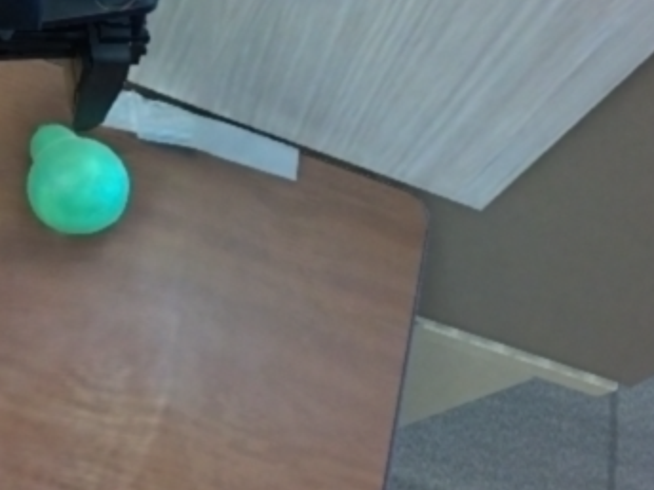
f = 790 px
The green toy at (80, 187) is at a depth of 12.1 inches.
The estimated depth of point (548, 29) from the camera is 12.5 inches.
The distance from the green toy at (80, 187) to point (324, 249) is 4.9 inches.
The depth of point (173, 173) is 14.5 inches.
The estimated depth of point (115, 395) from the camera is 12.6 inches.
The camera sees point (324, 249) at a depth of 15.0 inches.
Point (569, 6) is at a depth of 12.1 inches.
